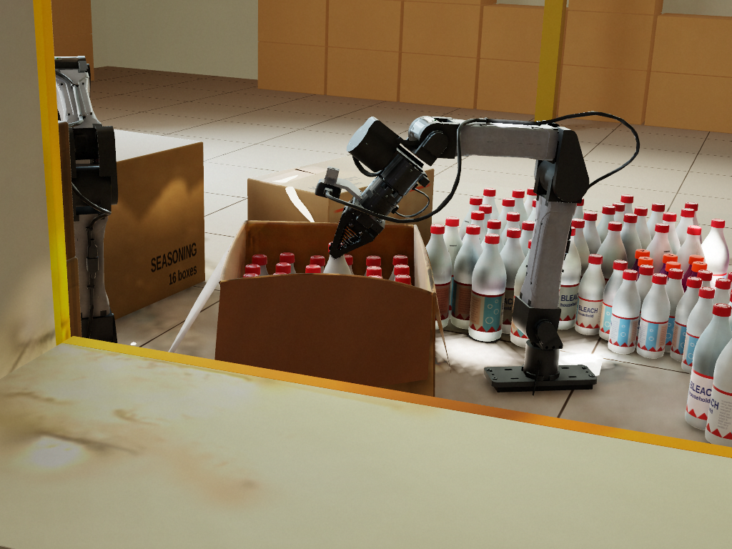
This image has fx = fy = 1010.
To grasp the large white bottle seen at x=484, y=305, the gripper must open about 0.07 m.
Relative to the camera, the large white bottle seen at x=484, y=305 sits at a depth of 2.03 m.
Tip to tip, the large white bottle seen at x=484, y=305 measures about 0.20 m.
